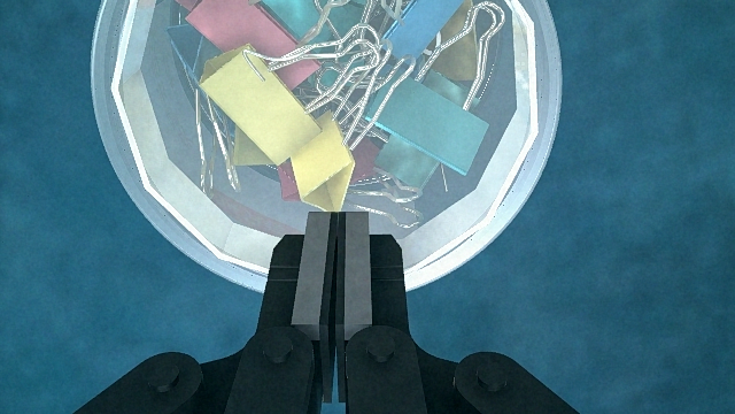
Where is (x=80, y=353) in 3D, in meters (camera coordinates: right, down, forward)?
(-0.108, 0.055, 0.251)

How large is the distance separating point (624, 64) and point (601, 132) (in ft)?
0.074

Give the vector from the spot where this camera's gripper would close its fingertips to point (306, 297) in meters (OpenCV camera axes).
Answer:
(-0.005, 0.005, -0.025)

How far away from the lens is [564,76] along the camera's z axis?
213 millimetres

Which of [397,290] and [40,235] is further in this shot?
[40,235]

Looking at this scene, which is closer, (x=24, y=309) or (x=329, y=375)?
(x=329, y=375)

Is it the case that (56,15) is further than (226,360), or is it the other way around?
(56,15)

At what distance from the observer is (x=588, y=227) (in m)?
0.233

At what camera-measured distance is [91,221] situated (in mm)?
231

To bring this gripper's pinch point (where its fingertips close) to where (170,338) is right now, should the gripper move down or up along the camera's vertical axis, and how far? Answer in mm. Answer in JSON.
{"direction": "down", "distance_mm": 37}

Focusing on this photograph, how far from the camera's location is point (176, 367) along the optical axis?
0.108 meters

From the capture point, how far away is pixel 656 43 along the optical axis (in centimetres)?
20.9

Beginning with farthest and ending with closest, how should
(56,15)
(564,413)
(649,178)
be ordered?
(649,178) → (56,15) → (564,413)

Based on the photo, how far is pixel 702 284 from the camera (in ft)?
0.794

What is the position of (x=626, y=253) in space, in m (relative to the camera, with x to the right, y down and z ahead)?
(0.092, 0.017, 0.237)

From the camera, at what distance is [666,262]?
0.783 ft

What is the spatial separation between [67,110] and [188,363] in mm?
138

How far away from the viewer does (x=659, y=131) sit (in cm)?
22.0

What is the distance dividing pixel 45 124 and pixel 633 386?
23.3 centimetres

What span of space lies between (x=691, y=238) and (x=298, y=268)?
161 mm

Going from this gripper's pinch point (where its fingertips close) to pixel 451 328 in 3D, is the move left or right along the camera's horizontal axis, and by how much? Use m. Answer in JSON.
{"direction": "right", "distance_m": 0.038}

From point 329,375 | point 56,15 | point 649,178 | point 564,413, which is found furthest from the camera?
point 649,178

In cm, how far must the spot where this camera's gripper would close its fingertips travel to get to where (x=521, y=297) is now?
11.4

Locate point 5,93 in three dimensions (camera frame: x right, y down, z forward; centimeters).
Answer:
(-11.6, -3.6, 21.4)

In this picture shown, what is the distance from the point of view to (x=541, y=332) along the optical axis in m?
0.249

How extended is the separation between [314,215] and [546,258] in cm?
12.0
